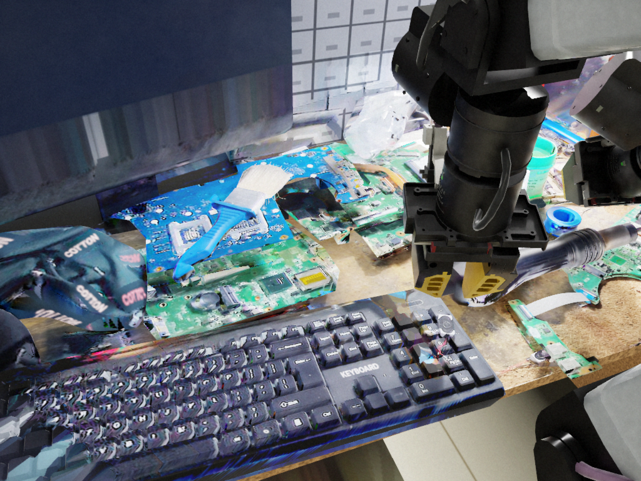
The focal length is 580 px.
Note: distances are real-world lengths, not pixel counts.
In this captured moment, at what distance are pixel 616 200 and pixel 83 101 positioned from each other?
533 millimetres

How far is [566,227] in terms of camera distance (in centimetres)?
68.5

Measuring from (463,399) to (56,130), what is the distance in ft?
1.445

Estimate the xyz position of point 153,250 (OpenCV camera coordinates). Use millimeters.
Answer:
(-176, 10, 608)

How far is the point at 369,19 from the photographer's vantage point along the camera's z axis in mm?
767

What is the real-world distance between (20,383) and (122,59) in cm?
30.2

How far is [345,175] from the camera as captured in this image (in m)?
0.698

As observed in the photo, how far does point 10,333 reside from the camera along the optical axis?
516 millimetres

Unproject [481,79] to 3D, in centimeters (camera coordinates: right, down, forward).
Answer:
(9.2, -9.2, 33.1)

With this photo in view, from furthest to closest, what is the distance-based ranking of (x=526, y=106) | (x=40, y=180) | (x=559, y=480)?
1. (x=40, y=180)
2. (x=526, y=106)
3. (x=559, y=480)

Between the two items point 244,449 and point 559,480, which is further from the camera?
point 244,449

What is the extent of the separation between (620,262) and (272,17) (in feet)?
1.547

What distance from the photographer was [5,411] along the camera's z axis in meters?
0.451

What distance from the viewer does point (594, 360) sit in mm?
539

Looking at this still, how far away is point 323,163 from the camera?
727mm

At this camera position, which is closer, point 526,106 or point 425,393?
point 526,106

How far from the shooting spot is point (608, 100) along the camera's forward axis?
1.593 feet
